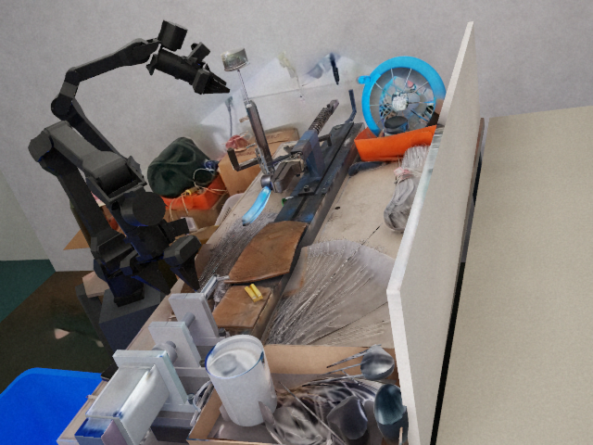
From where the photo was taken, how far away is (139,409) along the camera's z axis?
0.79 m

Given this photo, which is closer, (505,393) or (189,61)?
(505,393)

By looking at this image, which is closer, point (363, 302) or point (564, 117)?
point (363, 302)

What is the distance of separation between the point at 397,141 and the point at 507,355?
0.79 meters

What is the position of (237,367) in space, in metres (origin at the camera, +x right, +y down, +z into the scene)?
(-0.081, 0.199, 0.814)

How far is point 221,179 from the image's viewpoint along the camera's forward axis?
2.25m

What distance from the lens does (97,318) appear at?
6.731 ft

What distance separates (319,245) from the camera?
1.27 m

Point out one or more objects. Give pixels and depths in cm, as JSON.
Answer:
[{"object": "dark blue machine", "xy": [324, 170], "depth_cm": 156.4}, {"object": "brown board", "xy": [271, 259], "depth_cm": 122.5}, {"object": "white cup", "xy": [245, 375], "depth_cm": 78.8}]

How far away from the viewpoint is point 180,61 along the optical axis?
158.6cm

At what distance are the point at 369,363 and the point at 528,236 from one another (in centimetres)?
52.9

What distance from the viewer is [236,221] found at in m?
1.53

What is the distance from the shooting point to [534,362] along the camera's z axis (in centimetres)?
88.4

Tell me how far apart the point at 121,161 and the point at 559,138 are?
106.7 centimetres

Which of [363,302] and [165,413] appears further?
[363,302]

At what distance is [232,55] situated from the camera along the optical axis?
141.6 cm

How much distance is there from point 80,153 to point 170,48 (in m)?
0.60

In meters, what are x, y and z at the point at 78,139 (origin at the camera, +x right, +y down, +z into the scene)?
(-0.405, -0.154, 1.102)
